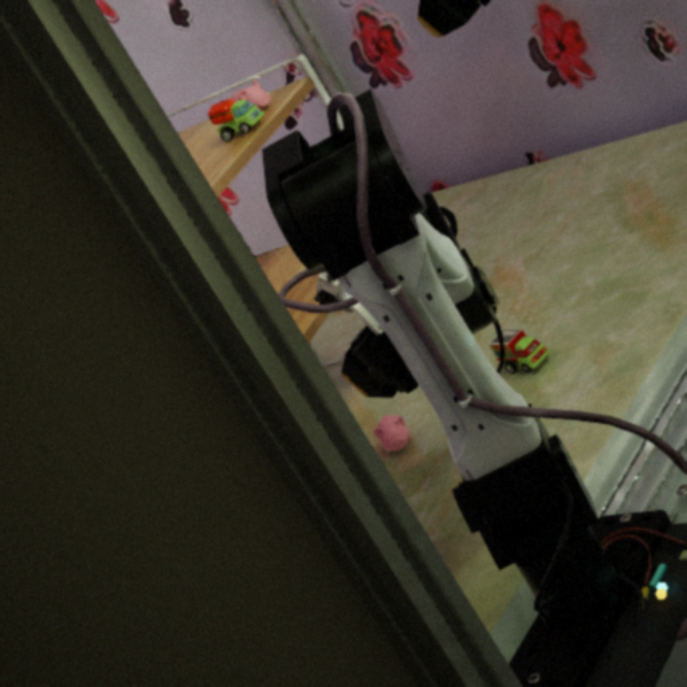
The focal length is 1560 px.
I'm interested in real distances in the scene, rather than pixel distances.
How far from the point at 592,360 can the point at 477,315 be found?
0.317 m

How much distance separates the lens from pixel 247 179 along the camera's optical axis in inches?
83.00

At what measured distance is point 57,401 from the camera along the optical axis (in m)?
0.784

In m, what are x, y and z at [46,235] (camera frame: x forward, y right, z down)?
(0.707, -0.134, -0.049)

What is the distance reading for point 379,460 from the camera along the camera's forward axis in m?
0.689

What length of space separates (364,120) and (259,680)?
397mm

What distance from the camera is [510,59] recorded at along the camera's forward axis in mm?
2074

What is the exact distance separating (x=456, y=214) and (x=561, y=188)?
0.576ft

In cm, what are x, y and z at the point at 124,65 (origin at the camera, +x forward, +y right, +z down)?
(61.5, -8.6, -10.9)

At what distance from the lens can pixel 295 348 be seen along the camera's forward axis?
0.661m

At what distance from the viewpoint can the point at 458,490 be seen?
116.6 centimetres

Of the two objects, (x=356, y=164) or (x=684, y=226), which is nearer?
(x=356, y=164)

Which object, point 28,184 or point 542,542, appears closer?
point 28,184

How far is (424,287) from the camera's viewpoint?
1.056m

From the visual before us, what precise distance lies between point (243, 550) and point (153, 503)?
0.177ft

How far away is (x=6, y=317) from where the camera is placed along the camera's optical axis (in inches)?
30.00

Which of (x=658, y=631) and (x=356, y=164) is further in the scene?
(x=658, y=631)
